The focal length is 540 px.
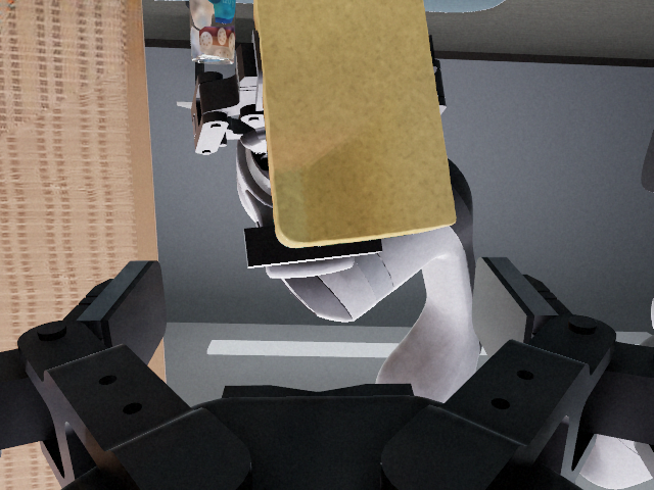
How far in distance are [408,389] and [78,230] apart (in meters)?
0.946

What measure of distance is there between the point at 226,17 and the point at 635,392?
0.661 metres

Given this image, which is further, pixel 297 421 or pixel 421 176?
pixel 421 176

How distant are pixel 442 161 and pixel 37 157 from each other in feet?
2.830

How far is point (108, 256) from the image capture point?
0.945m

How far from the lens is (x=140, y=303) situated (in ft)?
0.426

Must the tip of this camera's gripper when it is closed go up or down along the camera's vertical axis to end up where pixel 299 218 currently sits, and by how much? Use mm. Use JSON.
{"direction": "up", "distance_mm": 20}

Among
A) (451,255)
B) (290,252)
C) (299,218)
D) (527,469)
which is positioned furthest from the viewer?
(451,255)

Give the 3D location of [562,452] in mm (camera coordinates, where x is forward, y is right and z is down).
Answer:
(85, 37, 33)

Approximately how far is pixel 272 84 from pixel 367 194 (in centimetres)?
5.5

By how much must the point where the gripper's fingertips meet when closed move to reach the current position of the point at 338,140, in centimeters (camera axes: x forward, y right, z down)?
(5.2, 0.7, -5.1)

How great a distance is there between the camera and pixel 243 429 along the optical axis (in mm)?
78

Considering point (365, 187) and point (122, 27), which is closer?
point (365, 187)

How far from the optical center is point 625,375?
0.322 feet

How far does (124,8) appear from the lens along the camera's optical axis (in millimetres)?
870

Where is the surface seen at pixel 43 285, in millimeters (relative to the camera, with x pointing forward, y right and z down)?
(933, -488, 69)

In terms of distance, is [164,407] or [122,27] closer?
[164,407]

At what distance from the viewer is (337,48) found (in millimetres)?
210

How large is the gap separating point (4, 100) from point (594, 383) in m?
0.989

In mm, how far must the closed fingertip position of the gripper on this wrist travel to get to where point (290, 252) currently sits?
201

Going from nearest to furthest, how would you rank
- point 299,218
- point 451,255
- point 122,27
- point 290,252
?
point 299,218, point 290,252, point 451,255, point 122,27

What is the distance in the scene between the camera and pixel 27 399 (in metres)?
0.099

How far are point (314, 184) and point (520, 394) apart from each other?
139 mm

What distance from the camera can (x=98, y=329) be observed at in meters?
0.111

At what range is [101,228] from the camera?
0.933 m

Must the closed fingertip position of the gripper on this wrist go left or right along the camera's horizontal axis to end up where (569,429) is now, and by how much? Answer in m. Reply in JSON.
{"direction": "right", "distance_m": 0.040}

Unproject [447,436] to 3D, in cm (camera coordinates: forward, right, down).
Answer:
(6.4, 1.4, 2.3)
